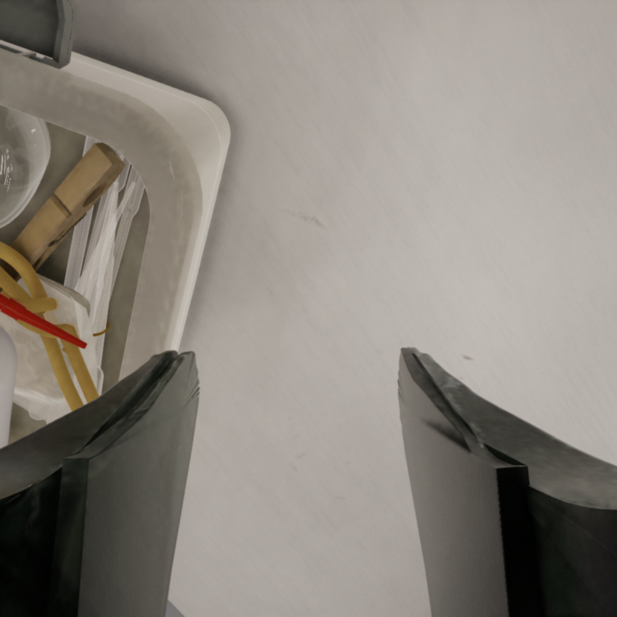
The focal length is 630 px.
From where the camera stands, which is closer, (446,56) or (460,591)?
(460,591)

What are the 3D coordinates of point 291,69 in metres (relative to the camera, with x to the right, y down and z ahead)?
(-0.008, -0.114, 0.302)

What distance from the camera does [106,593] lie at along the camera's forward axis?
0.077 m

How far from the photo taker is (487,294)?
0.338m

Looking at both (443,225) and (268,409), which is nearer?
(443,225)

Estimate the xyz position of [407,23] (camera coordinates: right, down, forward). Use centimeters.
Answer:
(4.5, -12.9, 28.6)

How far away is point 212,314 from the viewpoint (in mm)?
367

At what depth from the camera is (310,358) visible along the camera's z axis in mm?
370

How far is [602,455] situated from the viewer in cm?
37.1

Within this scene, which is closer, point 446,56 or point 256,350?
point 446,56

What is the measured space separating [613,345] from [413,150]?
152mm

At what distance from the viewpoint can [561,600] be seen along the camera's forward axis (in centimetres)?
6.3

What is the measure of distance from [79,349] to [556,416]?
272mm

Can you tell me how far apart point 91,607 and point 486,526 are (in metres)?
0.046

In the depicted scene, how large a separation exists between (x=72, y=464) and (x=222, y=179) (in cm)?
26.8

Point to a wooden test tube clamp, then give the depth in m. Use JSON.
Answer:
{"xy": [41, 240], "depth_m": 0.321}

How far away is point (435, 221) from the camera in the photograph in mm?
324

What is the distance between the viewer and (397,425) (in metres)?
0.382
